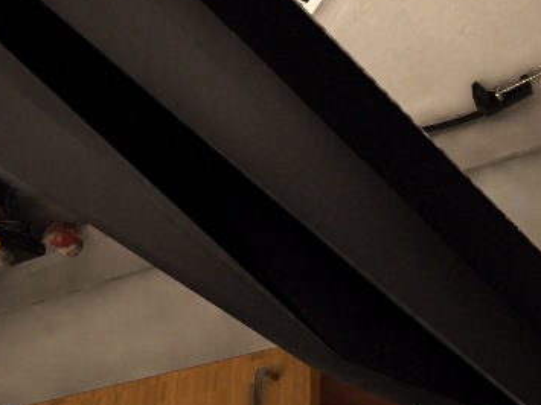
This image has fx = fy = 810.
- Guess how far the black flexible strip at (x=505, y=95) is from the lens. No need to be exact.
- Around 1.2 meters
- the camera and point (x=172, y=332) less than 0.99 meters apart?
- No
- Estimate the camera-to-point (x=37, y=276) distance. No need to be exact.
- Around 1.7 meters
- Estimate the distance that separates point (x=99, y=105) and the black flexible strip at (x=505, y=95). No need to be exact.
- Around 1.2 meters
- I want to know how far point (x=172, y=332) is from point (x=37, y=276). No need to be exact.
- Around 0.4 meters
